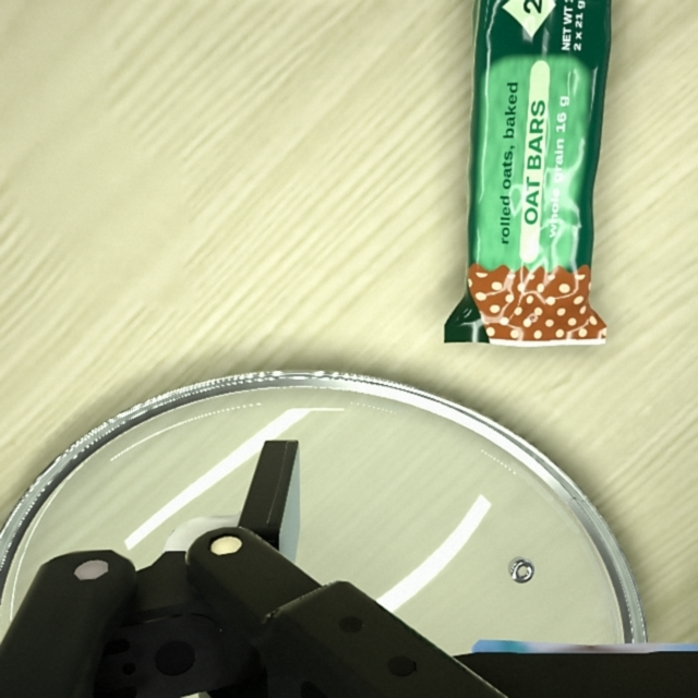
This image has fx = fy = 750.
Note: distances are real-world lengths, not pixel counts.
point-to-point distance the spot at (472, 35)–the spot at (51, 221): 15.9cm
depth of the green snack packet at (518, 71): 23.0cm
viewer distance to the spot at (51, 221): 27.1cm
the spot at (426, 253) camera distance: 27.1cm
nearer to lens (the spot at (148, 400) / the spot at (493, 110)): The spot at (493, 110)
farther one between the spot at (622, 371) and the spot at (472, 35): The spot at (622, 371)
viewer distance to the spot at (368, 656): 8.3cm
Euclidean the green snack packet at (518, 71)–the spot at (148, 400): 16.8cm
